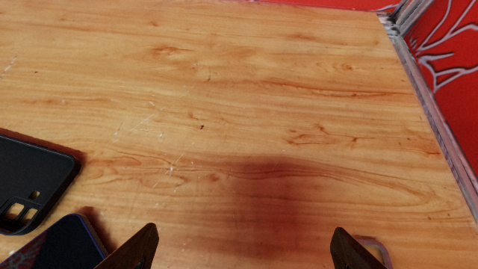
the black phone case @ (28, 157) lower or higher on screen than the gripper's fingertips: Higher.
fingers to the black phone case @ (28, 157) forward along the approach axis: 8.9 cm.
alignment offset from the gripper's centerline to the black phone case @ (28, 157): Left by 22.5 cm, down by 1.5 cm.
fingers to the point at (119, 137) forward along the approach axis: 11.7 cm.
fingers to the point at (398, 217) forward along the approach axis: 6.9 cm.
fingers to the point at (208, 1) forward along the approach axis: 35.1 cm.
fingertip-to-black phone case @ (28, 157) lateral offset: Left by 22.5 cm.
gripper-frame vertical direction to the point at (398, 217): Down.
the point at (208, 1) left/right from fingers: Left by 7.3 cm.
